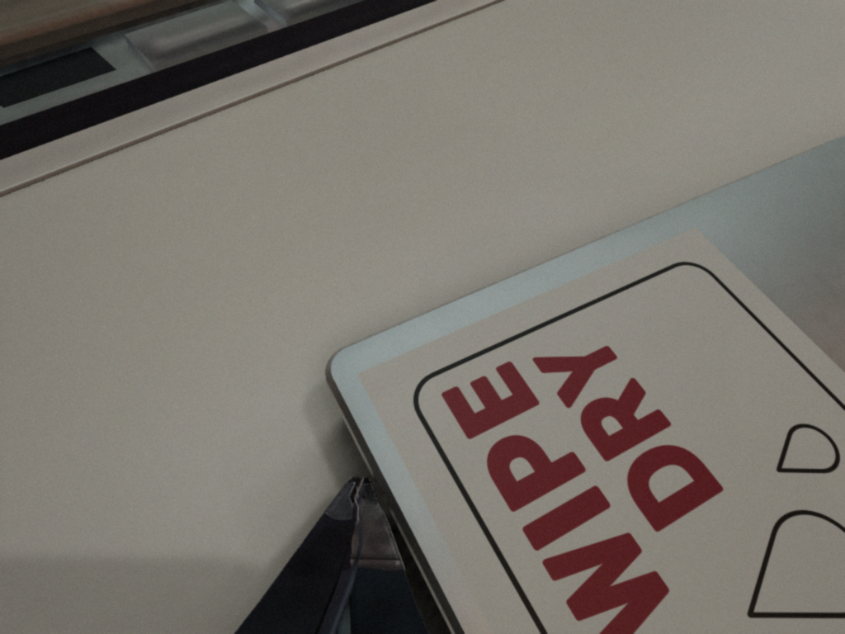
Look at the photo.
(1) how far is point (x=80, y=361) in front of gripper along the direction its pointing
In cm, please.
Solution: Something like 3.5 cm.
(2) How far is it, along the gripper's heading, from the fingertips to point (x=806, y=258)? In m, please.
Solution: Estimated 0.047 m.
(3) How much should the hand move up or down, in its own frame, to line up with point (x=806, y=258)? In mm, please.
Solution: The gripper should go 29 mm up.
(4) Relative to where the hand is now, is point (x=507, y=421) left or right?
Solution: For point (x=507, y=421), it's right.
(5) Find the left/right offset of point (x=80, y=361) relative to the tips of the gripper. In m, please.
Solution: 0.067 m left, roughly.
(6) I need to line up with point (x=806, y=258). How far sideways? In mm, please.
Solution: 102 mm right or so.
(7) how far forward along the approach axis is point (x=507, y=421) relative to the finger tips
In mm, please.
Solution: Roughly 7 mm ahead of the tips.
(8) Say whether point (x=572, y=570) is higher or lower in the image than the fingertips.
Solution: Point (x=572, y=570) is lower in the image.
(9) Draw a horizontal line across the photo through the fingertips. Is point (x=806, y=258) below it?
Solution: No.
